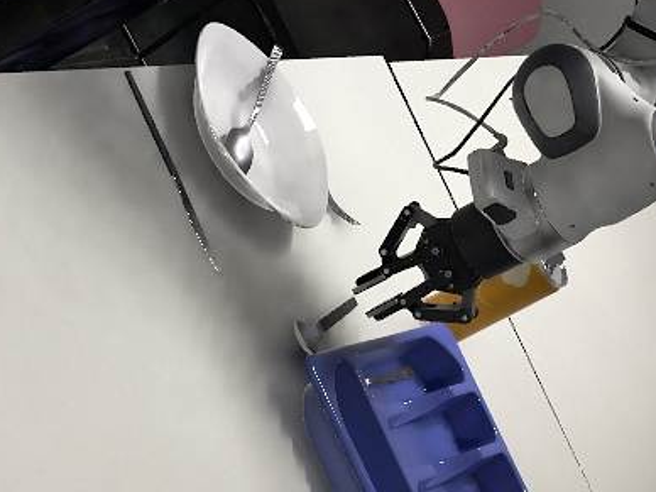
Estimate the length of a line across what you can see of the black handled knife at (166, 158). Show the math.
Real size ≈ 21.4 cm
Edges: (127, 71), (218, 273)
Size in the image = √((218 − 127)² + (273 − 71)²) = 222 px
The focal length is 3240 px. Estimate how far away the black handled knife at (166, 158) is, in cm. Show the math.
Distance from the camera = focal length × real size / size in the image = 3240 × 21.4 / 222 = 312.3 cm
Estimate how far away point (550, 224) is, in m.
3.04
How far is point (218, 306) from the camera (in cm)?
302.9
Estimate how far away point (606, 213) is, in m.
3.03
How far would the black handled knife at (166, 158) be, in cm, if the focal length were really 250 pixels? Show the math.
Distance from the camera = focal length × real size / size in the image = 250 × 21.4 / 222 = 24.1 cm
